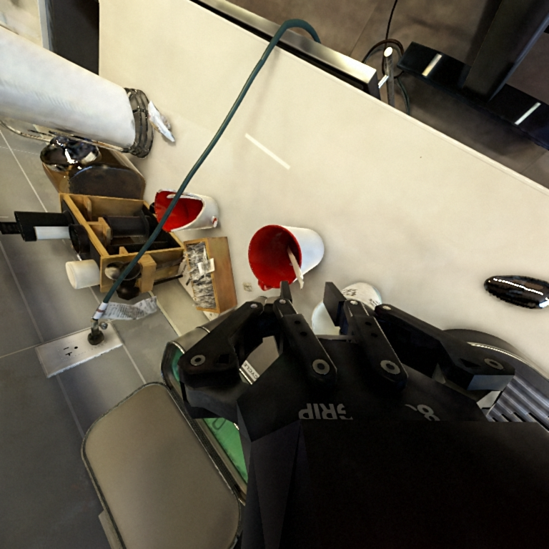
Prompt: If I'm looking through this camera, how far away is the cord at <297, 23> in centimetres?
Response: 30.0

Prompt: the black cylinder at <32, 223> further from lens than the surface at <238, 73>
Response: Yep.

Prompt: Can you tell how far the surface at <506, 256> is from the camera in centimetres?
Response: 21.8

